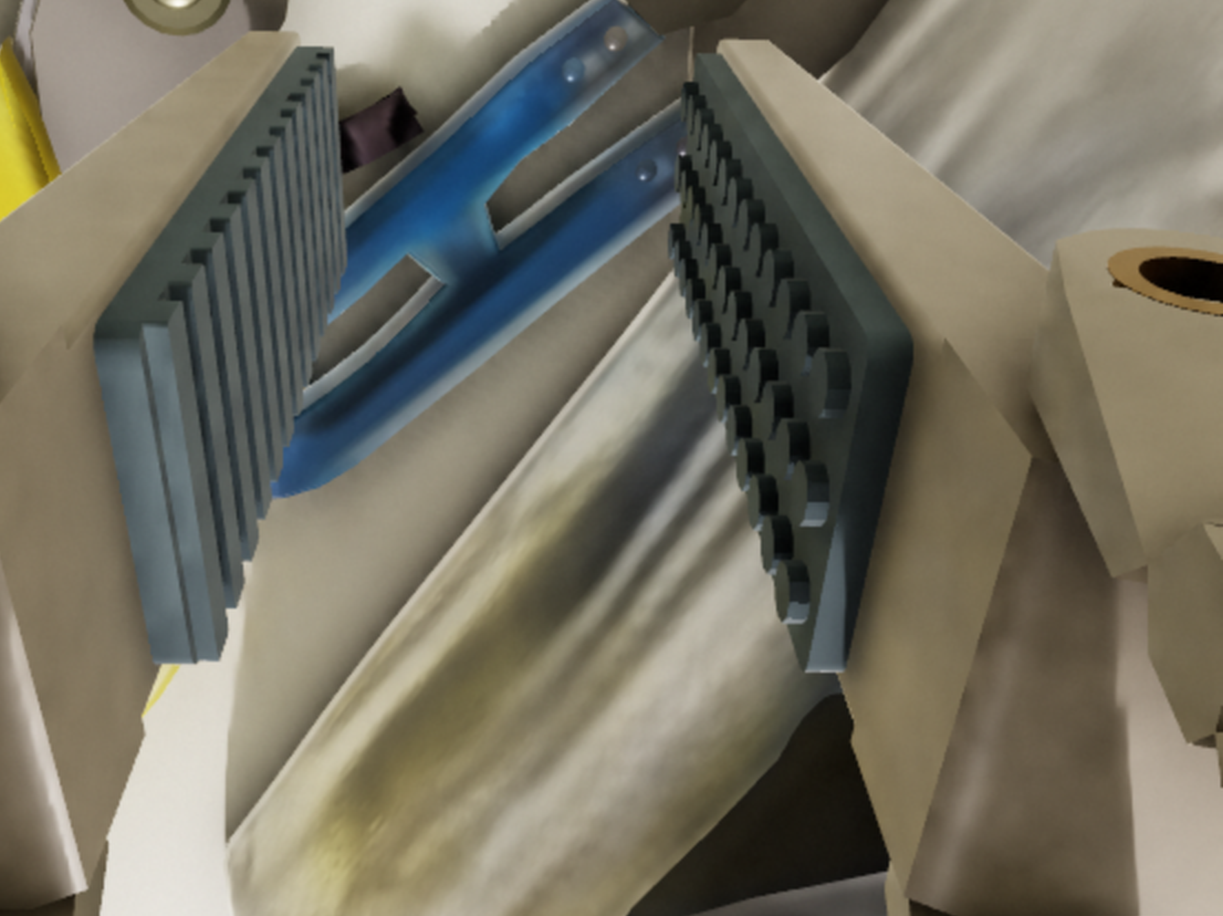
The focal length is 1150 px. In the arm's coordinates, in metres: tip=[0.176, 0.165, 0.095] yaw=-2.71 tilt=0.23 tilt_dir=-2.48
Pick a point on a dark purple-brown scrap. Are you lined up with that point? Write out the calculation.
Dark purple-brown scrap: at (390, 125)
Spot straight below the gripper: (449, 96)
Gap right in the picture ≈ -0.008 m
Gap up in the picture ≈ -0.002 m
Picture right, in the arm's axes = (cos(yaw), sin(yaw)) = (cos(-2.71), sin(-2.71)) = (-0.908, -0.418)
Picture up, in the arm's axes = (-sin(yaw), cos(yaw)) = (0.418, -0.908)
Move = gap right × picture right + gap up × picture up = -0.008 × (-0.908, -0.418) + (-0.002) × (0.418, -0.908) = (0.006, 0.005) m
New position = tip + move = (0.176, 0.165) + (0.006, 0.005) = (0.182, 0.170) m
Length of the move = √(0.006² + 0.005²) = 0.008 m
Lined up (within 0.02 m)? 0.008 < 0.02, so yes
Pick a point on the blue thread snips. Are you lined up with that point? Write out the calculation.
Blue thread snips: at (531, 255)
Spot straight below the gripper: (449, 96)
Gap right in the picture ≈ 0.008 m
Gap up in the picture ≈ -0.016 m
Picture right, in the arm's axes = (cos(yaw), sin(yaw)) = (cos(-2.71), sin(-2.71)) = (-0.908, -0.418)
Picture up, in the arm's axes = (-sin(yaw), cos(yaw)) = (0.418, -0.908)
Move = gap right × picture right + gap up × picture up = 0.008 × (-0.908, -0.418) + (-0.016) × (0.418, -0.908) = (-0.014, 0.011) m
New position = tip + move = (0.176, 0.165) + (-0.014, 0.011) = (0.162, 0.176) m
Length of the move = √((-0.014)² + 0.011²) = 0.018 m
Lined up (within 0.02 m)? 0.018 < 0.02, so yes
